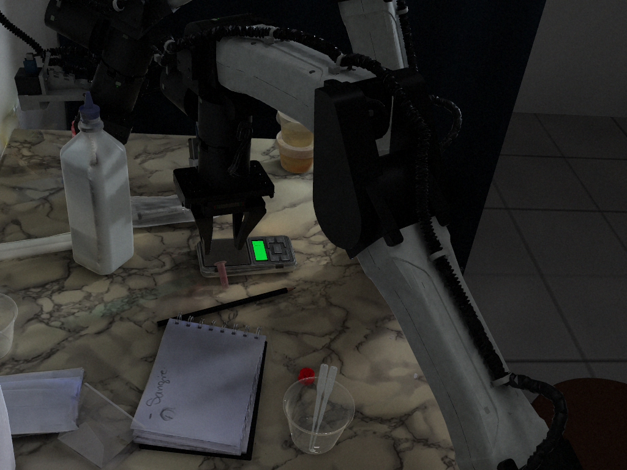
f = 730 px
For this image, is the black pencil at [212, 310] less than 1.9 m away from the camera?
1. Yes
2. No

1

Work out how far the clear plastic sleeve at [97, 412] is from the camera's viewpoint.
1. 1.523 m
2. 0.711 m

2

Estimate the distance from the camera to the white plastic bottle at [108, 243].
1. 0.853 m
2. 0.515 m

1

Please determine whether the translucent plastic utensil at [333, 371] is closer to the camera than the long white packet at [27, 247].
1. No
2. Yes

2

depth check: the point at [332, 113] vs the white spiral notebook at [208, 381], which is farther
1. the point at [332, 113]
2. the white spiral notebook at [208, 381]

2

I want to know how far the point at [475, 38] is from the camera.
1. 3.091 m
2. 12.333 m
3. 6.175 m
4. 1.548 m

4

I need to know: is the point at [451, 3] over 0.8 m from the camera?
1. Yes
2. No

1

